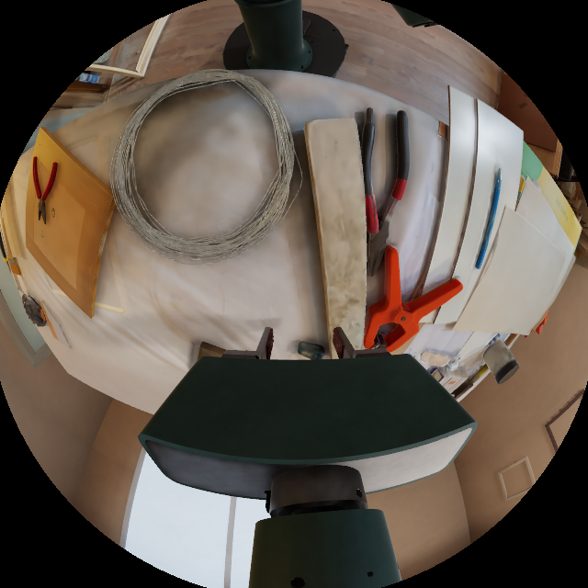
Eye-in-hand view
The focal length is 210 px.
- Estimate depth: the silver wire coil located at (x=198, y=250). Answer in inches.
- 8.0 inches
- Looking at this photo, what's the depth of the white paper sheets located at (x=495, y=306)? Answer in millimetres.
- 247 millimetres
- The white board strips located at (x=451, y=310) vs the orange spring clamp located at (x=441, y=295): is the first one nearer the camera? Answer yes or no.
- no
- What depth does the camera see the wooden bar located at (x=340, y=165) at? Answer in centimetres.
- 15.0 centimetres
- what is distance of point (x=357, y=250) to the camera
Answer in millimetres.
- 193 millimetres
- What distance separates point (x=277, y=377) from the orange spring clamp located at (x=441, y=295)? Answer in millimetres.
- 225 millimetres
